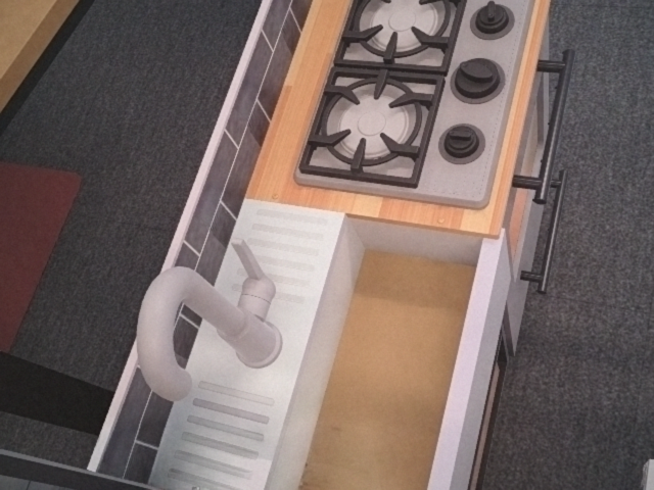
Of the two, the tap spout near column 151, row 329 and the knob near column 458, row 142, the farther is the knob.
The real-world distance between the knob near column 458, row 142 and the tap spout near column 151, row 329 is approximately 37.9 cm.
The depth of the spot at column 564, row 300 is 122.1 cm.
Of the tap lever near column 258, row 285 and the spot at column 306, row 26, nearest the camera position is the tap lever near column 258, row 285.
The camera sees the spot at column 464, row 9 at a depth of 84.0 cm.
